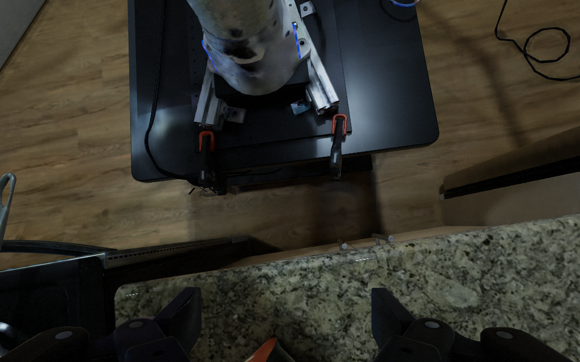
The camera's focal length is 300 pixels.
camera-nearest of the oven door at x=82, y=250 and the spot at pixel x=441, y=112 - the oven door at x=82, y=250
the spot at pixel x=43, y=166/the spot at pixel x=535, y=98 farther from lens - the spot at pixel x=43, y=166
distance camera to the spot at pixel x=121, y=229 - 1.44 meters
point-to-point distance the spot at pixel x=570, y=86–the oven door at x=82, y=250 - 1.85 meters
